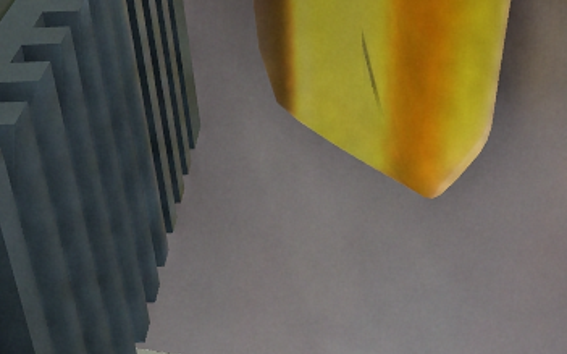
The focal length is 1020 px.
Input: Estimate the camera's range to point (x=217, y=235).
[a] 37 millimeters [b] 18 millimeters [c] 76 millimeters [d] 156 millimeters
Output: [d]
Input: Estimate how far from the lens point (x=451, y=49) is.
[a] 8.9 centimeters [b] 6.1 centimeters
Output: [a]
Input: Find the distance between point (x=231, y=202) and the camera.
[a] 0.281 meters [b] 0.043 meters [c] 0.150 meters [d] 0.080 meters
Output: [c]
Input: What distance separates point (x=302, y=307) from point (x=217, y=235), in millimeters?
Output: 17 millimeters
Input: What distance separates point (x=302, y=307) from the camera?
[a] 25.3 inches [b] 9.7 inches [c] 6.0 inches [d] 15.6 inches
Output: [c]
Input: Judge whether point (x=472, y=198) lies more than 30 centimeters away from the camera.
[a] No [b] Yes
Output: [a]
